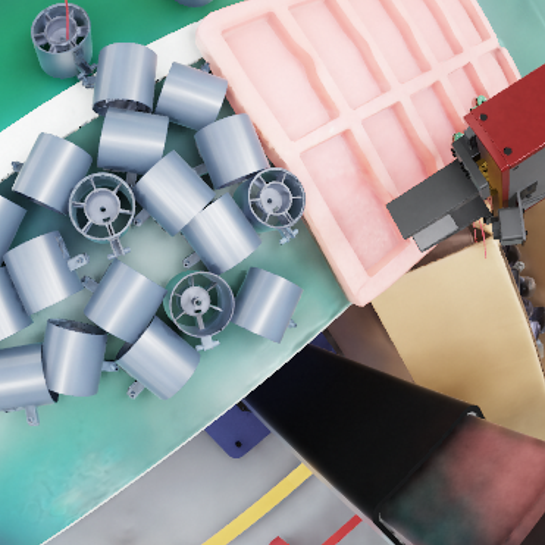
how far away is the spot at pixel x=12, y=12 from the camera in this shot
A: 22 centimetres
B: 64 centimetres
C: 45 centimetres
D: 31 centimetres
Answer: D: 31 centimetres
please estimate depth for the spot at pixel x=367, y=253
A: 71 centimetres
B: 44 centimetres
Answer: B: 44 centimetres
Depth estimate for the grey fan housing at x=219, y=243, please.
A: 73 centimetres
B: 24 centimetres
C: 50 centimetres
D: 34 centimetres
Answer: D: 34 centimetres
How far is the spot at pixel x=432, y=88 from where the picture was taken?
A: 47 centimetres
B: 95 centimetres
Answer: A: 47 centimetres
Is the spot at pixel x=203, y=154 located more distant from the camera compared to the spot at pixel x=348, y=33?
A: Yes
B: No
Answer: B: No
the depth at the spot at pixel x=318, y=338?
A: 118 centimetres
B: 228 centimetres
C: 61 centimetres
Answer: A: 118 centimetres
So how far away from us is the spot at pixel x=169, y=462 in this picture?
A: 106 centimetres
B: 38 centimetres
C: 63 centimetres
Answer: A: 106 centimetres
How far do you reckon the grey fan housing at x=219, y=243 is from the spot at pixel x=367, y=253?
A: 17 centimetres
B: 37 centimetres
Answer: A: 17 centimetres
